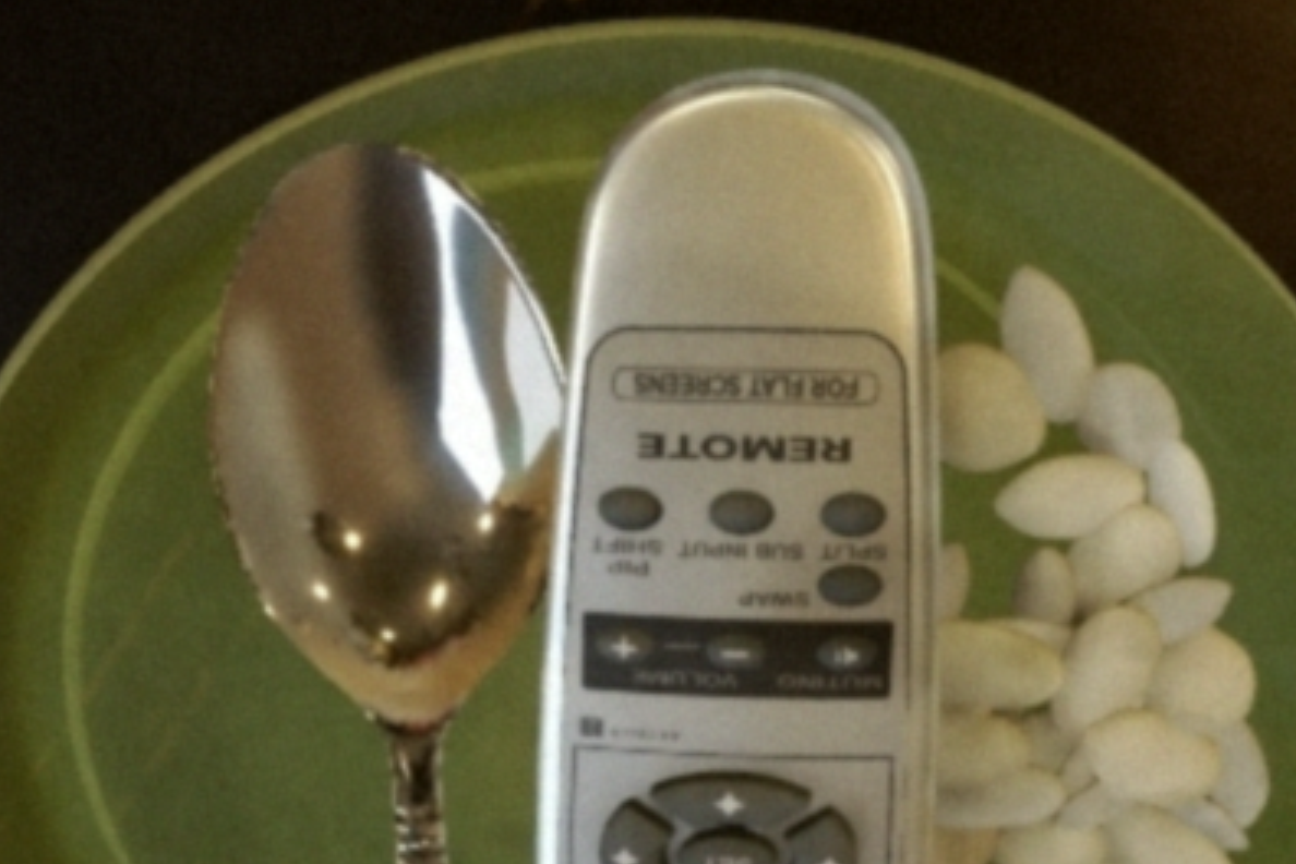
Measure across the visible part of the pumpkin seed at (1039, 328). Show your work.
Physical span ≈ 1.8 cm
Edges: (1010, 282), (1089, 405)
Span in the image = sqrt((1089 - 1010)^2 + (405 - 282)^2) = 146 px
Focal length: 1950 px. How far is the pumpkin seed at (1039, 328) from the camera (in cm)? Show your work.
Distance from the camera = focal length * physical span / span in the image = 1950 * 1.8 / 146 = 24.0 cm
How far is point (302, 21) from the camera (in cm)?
21.7
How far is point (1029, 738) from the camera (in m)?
0.254
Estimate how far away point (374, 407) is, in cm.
23.1
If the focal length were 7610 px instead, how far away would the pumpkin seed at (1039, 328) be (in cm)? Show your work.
Distance from the camera = focal length * physical span / span in the image = 7610 * 1.8 / 146 = 93.8 cm
